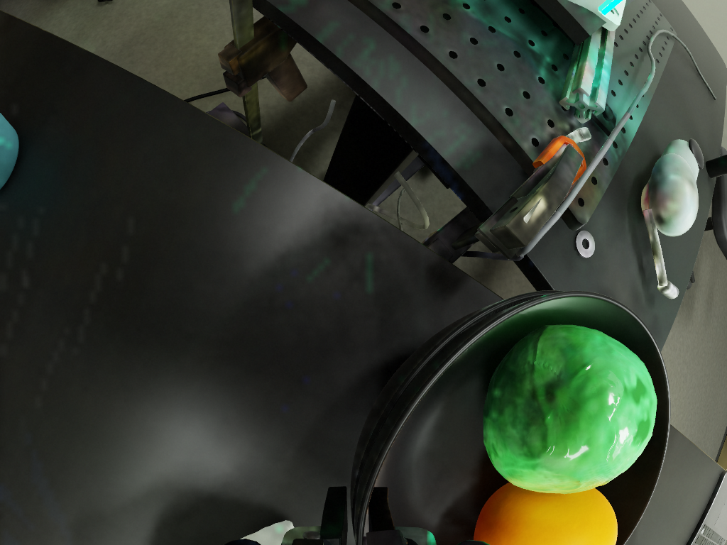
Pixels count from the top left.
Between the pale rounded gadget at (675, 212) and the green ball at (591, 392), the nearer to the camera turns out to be the green ball.
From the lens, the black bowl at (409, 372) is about 0.13 metres away.
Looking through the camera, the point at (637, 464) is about 0.14 metres away.
